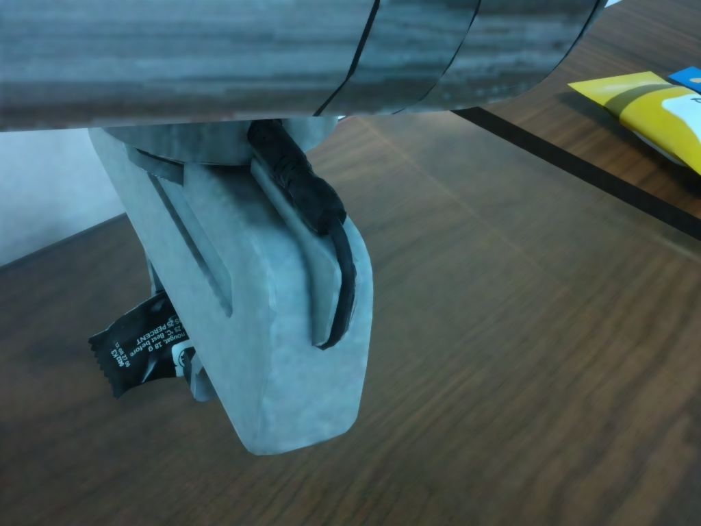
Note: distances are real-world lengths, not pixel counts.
Question: What is the distance between point column 630, row 422 and point column 496, row 316, measured point to point?
Answer: about 0.099 metres

Question: Could you estimate how much farther point column 99, row 235 is from the camera than point column 170, row 313?
Answer: about 0.166 metres

Question: how far between point column 385, row 376 and point column 265, row 193
Answer: about 0.229 metres

Question: whats closer to the camera point column 132, row 508 or point column 265, row 193
Answer: point column 265, row 193

Question: Taking 1 metre as the threshold, is point column 496, row 316 beyond it from the camera? Write 1 for yes and 0 for no.
Answer: 0

Question: In three-dimensional space, how far apart are point column 99, row 235 and point column 170, row 313?
Answer: about 0.187 metres

Question: what is distance of point column 385, row 376 to the camera
Answer: about 0.459 metres

